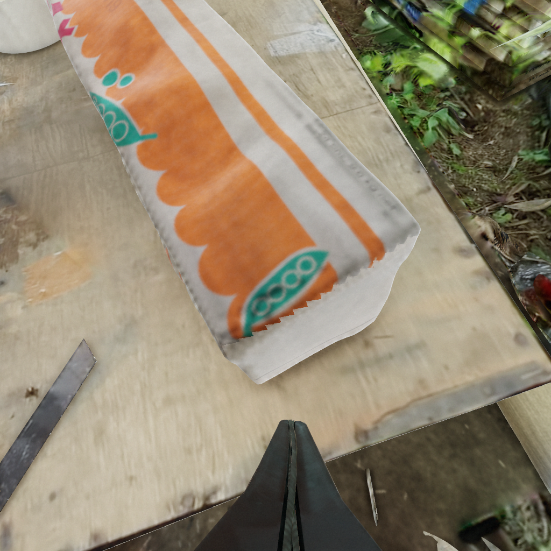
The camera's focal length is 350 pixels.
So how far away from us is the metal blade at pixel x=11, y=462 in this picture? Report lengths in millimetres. Roughly 203mm.
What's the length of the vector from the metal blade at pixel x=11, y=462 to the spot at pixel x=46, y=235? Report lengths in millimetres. The distance is about 160mm.
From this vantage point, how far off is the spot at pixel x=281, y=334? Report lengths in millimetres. Depth: 137mm.
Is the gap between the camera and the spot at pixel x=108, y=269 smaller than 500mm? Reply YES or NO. YES
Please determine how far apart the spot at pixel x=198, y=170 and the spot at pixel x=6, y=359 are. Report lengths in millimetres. The distance is about 191mm.
